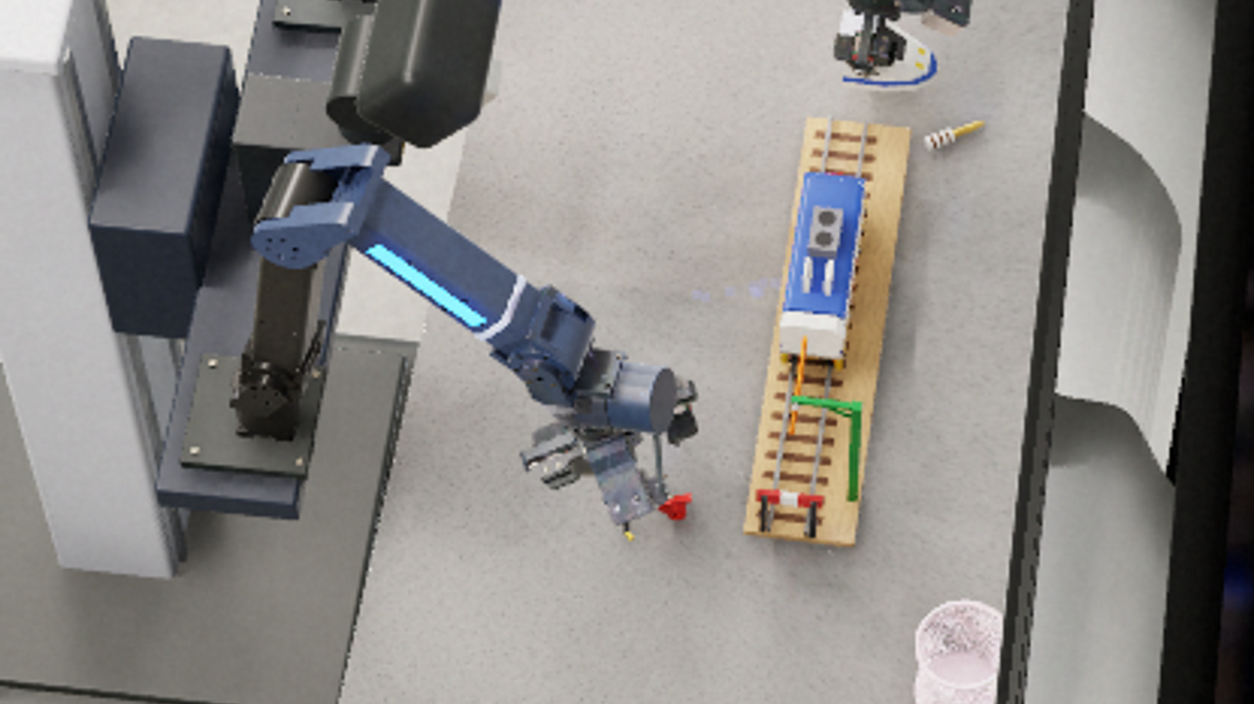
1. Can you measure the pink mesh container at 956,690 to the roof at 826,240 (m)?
Roughly 0.49 metres.
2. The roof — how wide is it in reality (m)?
Roughly 0.06 metres.
